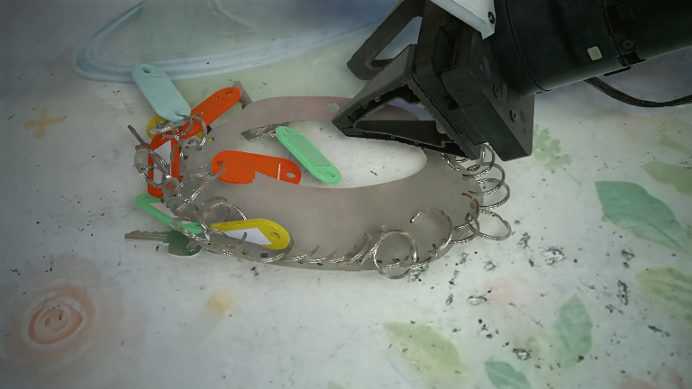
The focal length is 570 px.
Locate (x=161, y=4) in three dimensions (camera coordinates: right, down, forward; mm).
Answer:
(-131, -135, 404)

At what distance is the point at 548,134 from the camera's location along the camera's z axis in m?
0.332

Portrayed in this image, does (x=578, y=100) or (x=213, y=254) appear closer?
(x=213, y=254)

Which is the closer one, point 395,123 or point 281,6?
point 395,123

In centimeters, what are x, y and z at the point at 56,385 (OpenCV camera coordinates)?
(-13.6, 9.0, 26.6)

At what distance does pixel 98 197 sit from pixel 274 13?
0.173 meters

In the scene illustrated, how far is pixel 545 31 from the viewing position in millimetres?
237

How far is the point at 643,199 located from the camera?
30.7 centimetres

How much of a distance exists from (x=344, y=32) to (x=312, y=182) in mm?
121

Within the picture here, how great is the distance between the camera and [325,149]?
33.2 centimetres

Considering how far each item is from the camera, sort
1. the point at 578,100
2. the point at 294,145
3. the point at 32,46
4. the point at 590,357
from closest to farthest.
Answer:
the point at 590,357 → the point at 294,145 → the point at 578,100 → the point at 32,46

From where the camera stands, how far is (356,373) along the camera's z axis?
10.41 inches

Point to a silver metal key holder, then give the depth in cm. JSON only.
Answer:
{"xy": [328, 219], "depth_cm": 29.4}

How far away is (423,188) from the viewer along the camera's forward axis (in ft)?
1.007

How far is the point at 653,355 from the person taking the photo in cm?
26.4

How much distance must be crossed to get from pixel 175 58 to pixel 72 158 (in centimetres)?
9.4

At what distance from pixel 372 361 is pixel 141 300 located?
0.395ft

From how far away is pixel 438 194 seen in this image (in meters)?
0.304
